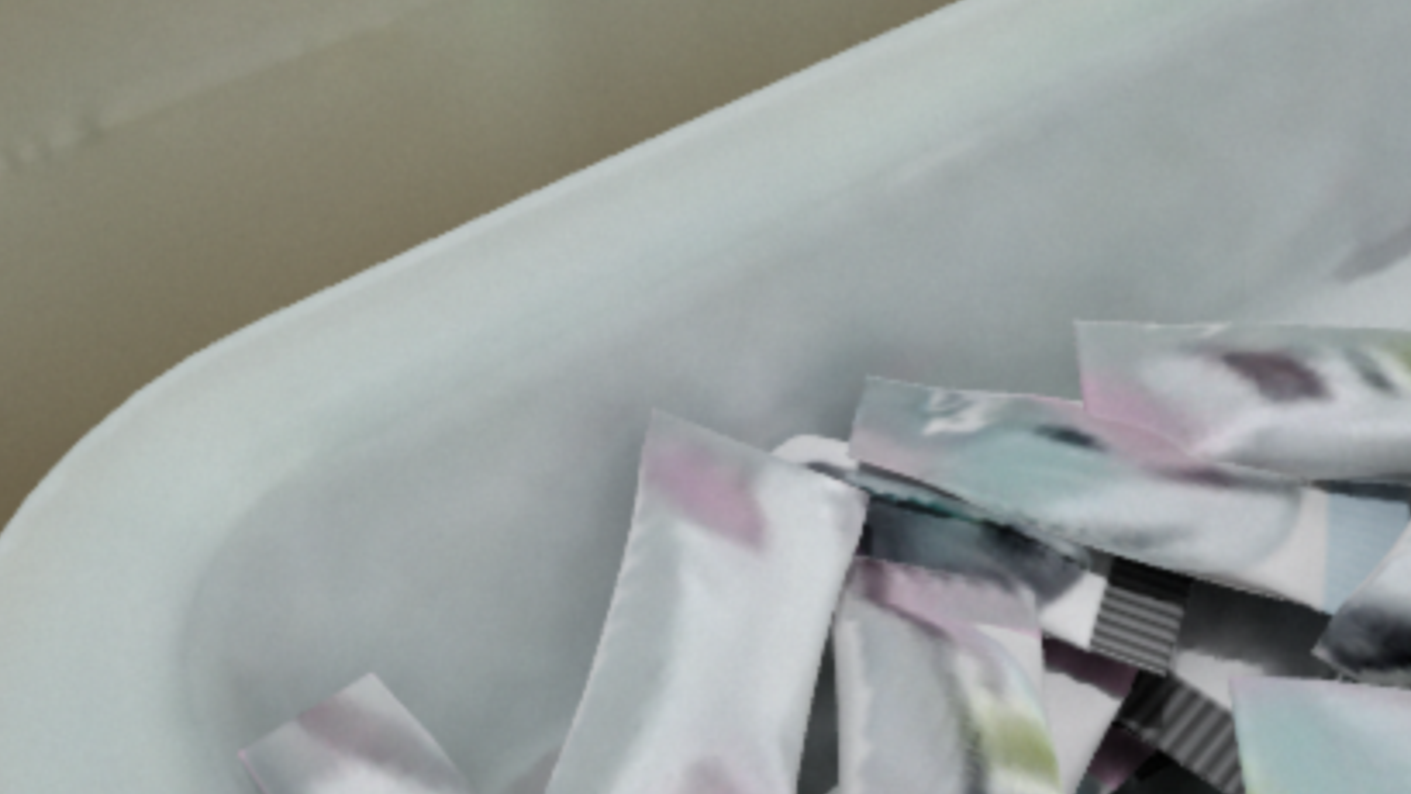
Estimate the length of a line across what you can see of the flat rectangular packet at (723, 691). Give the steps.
Physical size ≈ 2.1 cm
Endpoints: (597, 655), (806, 715)
Size in the image = sqrt((806 - 597)^2 + (715 - 655)^2) = 217 px
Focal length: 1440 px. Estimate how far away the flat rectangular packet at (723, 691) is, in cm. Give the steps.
Depth = focal length * physical size / size in the image = 1440 * 2.1 / 217 = 13.9 cm
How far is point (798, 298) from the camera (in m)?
0.18
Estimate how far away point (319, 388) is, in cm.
15.5
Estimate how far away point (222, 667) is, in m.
0.14
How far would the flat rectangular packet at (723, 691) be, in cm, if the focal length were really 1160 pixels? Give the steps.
Depth = focal length * physical size / size in the image = 1160 * 2.1 / 217 = 11.2 cm
